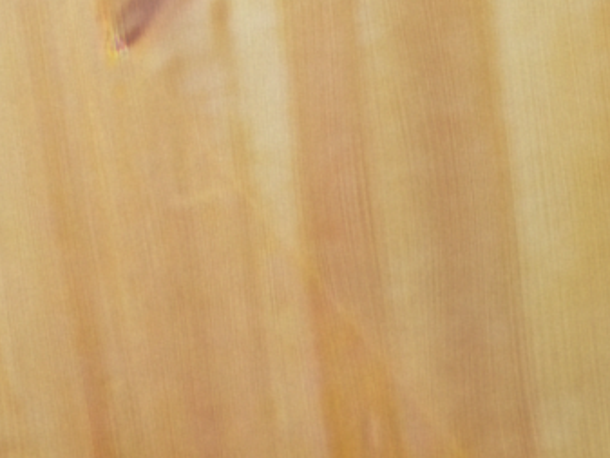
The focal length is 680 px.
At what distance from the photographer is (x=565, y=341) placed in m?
0.278

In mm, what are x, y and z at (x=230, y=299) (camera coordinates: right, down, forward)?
(-28, 26, 249)

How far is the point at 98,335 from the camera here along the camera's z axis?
0.236m

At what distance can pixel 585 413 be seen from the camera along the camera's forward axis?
278 mm

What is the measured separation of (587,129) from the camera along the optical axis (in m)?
0.283

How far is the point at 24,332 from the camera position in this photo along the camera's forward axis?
0.754ft

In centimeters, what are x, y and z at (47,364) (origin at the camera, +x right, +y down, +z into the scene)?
(-9.3, 4.9, 23.1)

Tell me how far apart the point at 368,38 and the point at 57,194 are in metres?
0.126

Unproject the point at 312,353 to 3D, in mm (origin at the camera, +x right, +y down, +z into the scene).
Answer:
(2, 47, 255)

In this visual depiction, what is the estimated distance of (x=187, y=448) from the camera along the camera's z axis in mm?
242

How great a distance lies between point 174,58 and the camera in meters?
0.249

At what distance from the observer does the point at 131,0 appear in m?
0.246

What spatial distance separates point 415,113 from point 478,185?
0.035m

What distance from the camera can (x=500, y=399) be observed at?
0.271 m
